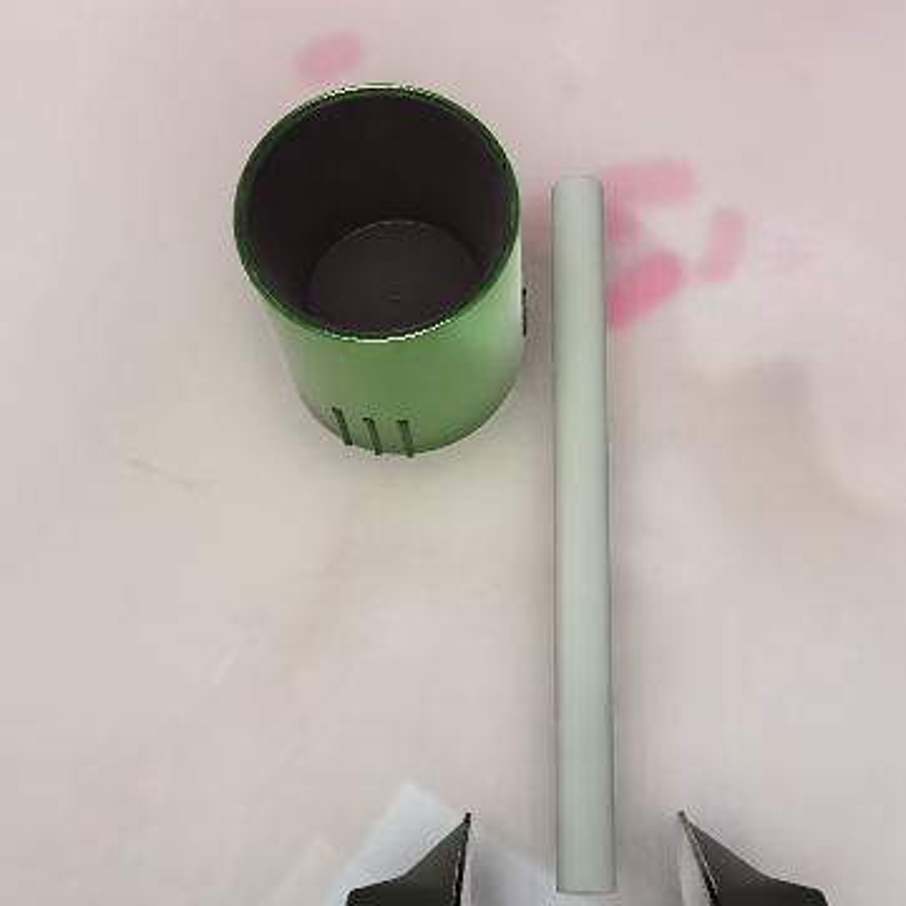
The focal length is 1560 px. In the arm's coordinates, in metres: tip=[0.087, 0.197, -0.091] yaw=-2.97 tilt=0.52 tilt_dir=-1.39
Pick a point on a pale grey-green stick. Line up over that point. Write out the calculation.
Pale grey-green stick: pixel (585, 298)
Where the gripper would land: (572, 835)
Gap right in the image ≈ 0.003 m
Gap up in the image ≈ 0.076 m
Image right, in the arm's axes = (cos(yaw), sin(yaw)) = (cos(-2.97), sin(-2.97)) = (-0.985, -0.171)
Image up, in the arm's axes = (-sin(yaw), cos(yaw)) = (0.171, -0.985)
Move = gap right * image right + gap up * image up = 0.003 * (-0.985, -0.171) + 0.076 * (0.171, -0.985) = (0.010, -0.075) m
Target = tip + move = (0.087, 0.197) + (0.010, -0.075) = (0.097, 0.122) m
Distance to move = sqrt(0.010^2 + (-0.075)^2) = 0.076 m
Already lined up (within 0.02 m)? 0.076 >= 0.02, so no
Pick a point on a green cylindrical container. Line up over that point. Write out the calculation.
Green cylindrical container: pixel (356, 192)
Where the gripper would land: (572, 835)
Gap right in the image ≈ -0.029 m
Gap up in the image ≈ 0.085 m
Image right, in the arm's axes = (cos(yaw), sin(yaw)) = (cos(-2.97), sin(-2.97)) = (-0.985, -0.171)
Image up, in the arm's axes = (-sin(yaw), cos(yaw)) = (0.171, -0.985)
Move = gap right * image right + gap up * image up = -0.029 * (-0.985, -0.171) + 0.085 * (0.171, -0.985) = (0.043, -0.079) m
Target = tip + move = (0.087, 0.197) + (0.043, -0.079) = (0.130, 0.118) m
Distance to move = sqrt(0.043^2 + (-0.079)^2) = 0.090 m
Already lined up (within 0.02 m)? 0.090 >= 0.02, so no
